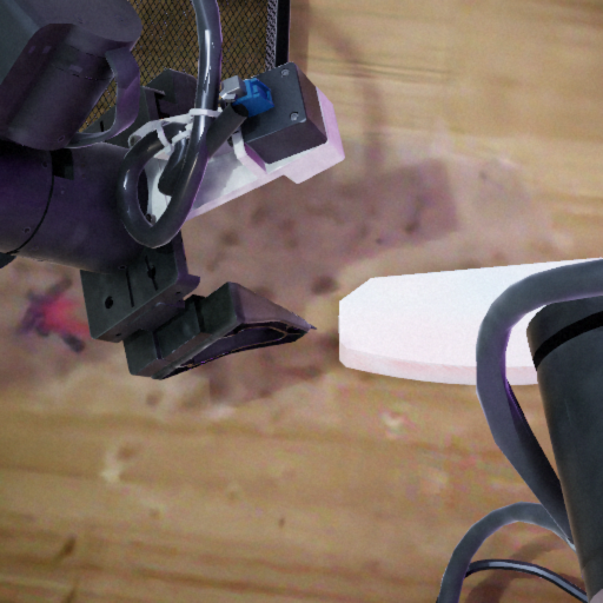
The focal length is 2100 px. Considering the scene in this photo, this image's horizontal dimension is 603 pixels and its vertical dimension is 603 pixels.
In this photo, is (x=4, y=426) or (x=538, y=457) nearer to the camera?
(x=538, y=457)

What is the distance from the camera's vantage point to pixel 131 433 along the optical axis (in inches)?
41.56

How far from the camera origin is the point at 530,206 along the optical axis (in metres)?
1.109

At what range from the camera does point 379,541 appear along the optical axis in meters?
1.032

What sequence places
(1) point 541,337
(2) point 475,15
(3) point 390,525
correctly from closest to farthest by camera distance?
1. (1) point 541,337
2. (3) point 390,525
3. (2) point 475,15

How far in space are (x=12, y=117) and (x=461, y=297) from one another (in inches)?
12.03

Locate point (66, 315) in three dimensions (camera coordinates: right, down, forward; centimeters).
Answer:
(-12.1, 0.7, 108.3)

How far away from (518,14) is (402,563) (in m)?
0.323

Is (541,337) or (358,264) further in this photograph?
(358,264)

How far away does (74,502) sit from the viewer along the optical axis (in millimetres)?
1040

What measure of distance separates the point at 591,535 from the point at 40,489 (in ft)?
1.562

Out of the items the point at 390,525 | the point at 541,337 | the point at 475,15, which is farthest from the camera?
the point at 475,15

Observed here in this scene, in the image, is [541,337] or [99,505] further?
[99,505]

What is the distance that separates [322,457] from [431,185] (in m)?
0.165

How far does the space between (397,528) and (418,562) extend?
0.020 meters

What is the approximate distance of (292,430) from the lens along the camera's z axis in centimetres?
105.6

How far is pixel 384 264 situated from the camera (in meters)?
1.095

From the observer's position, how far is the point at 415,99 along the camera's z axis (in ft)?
3.728

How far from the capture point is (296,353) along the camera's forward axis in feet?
3.523

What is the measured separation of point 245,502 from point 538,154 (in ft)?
0.818

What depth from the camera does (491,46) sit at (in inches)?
45.29

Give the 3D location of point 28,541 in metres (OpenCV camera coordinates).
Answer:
(-0.134, 0.118, 1.032)

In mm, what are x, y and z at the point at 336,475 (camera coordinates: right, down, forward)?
(17, 87, 1046)
